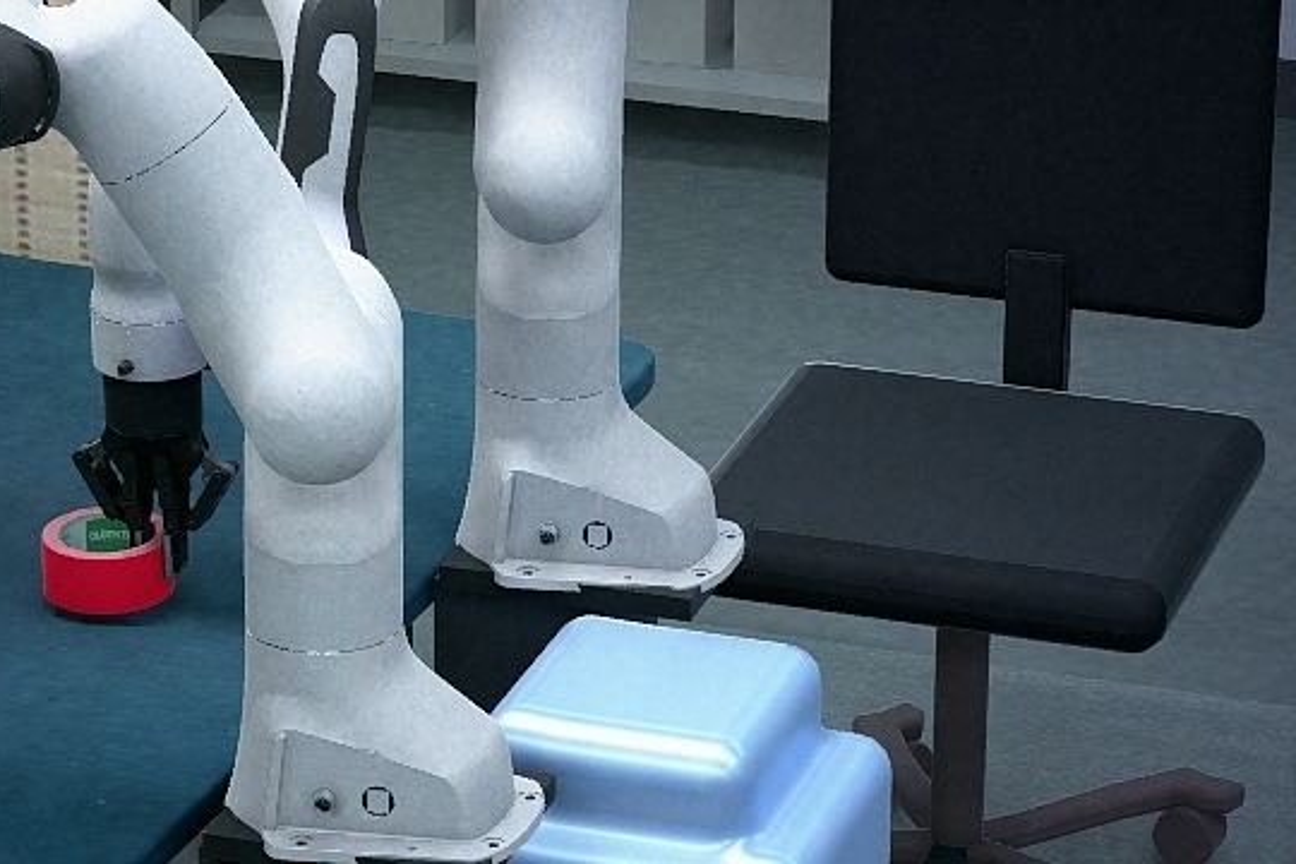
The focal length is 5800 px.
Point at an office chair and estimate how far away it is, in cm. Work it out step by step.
Position in the image: (1028, 483)
Endpoints: (753, 419), (1264, 438)
Apparent size = √((1264 - 753)² + (438 - 419)²) = 511 px
Actual size ≈ 48.8 cm
Depth = focal length × actual size / apparent size = 5800 × 48.8 / 511 = 553.9 cm
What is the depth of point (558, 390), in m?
4.425
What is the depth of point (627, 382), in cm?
487.9
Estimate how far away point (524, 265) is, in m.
4.421
